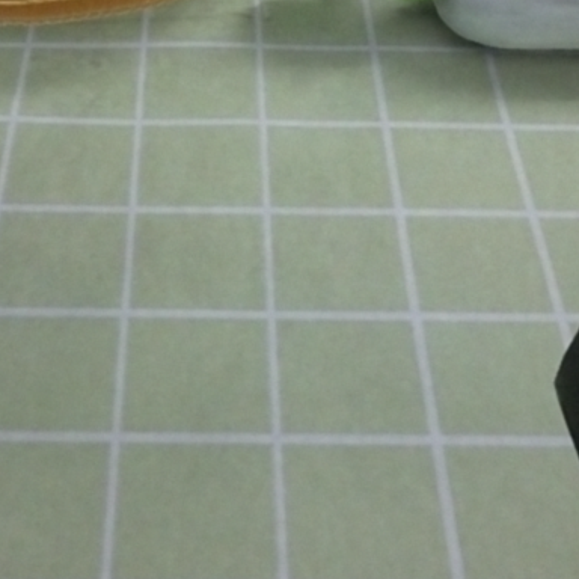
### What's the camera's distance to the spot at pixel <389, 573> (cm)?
19.6 centimeters

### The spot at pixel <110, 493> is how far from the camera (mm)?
194 millimeters

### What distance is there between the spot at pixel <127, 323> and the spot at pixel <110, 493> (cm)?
5.1 centimeters

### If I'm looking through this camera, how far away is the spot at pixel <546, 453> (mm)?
216 millimeters

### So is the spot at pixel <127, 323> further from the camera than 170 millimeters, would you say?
Yes

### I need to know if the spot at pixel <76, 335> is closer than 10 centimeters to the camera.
No

